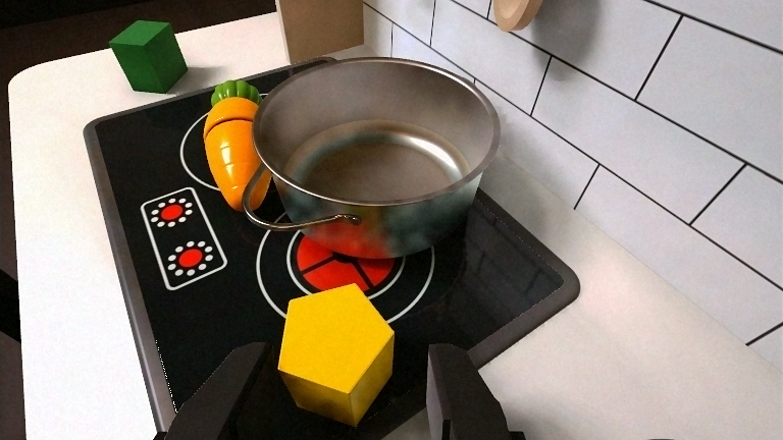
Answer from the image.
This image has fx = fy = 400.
### What's the depth of the green block located at (143, 51) in this frame? Answer in cm. No need to be exact. Return JSON.
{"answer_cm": 28}

### sideways + vertical offset from gripper axis to the green block located at (143, 51)
Answer in cm. No need to be exact. Return JSON. Positive means right and up.
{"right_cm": -16, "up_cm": 10}

### Before grasping the surface at (348, 73), should you move the gripper right? Return JSON.
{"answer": false}

### how to center the jaws on the surface at (486, 23)? left or right, up or down, how much
Answer in cm. No need to be exact. Return JSON. Use signs: + is right and up.
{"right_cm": 7, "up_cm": 12}

### End effector frame, image vertical: up or down toward the pot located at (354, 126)? Return JSON.
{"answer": "up"}

### How far forward must the end effector still travel before its fingertips come level with the pot? Answer in cm. No need to be exact. Return JSON.
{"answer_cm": 16}

